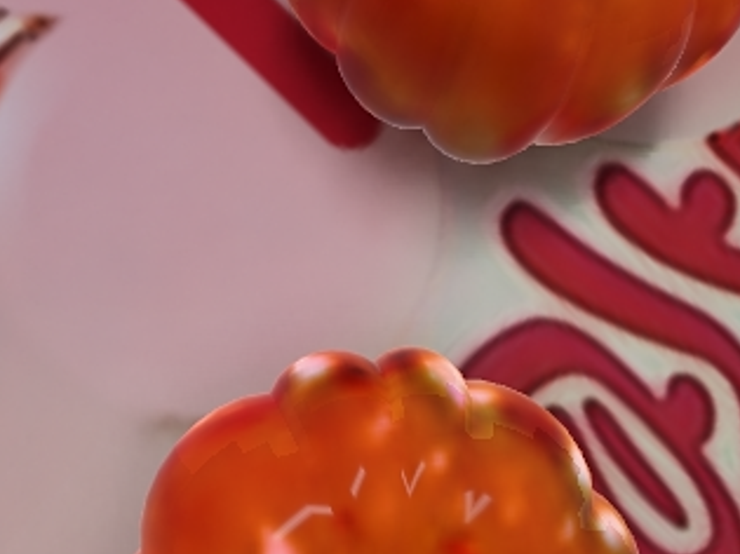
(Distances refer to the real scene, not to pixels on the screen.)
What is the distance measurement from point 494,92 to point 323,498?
67 mm

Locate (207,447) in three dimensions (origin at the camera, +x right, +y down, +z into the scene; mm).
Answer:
(-23, 24, 95)

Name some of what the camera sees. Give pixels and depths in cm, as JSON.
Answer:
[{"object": "orange pumpkin", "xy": [330, 529], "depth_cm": 8.6}]

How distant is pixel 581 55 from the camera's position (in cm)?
11.3

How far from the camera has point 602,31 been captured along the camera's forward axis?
0.367ft

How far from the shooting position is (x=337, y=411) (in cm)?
9.3

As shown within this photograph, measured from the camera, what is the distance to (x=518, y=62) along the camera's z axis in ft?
0.36

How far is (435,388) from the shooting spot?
3.85 inches

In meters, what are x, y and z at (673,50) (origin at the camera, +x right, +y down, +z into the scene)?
(0.048, -0.035, 0.118)

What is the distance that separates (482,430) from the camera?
9.6 centimetres

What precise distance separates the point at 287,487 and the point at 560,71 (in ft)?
0.24

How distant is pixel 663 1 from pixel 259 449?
3.46 inches

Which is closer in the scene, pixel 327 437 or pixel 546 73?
pixel 327 437

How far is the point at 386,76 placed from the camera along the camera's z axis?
0.392ft

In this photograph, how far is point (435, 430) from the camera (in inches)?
3.64
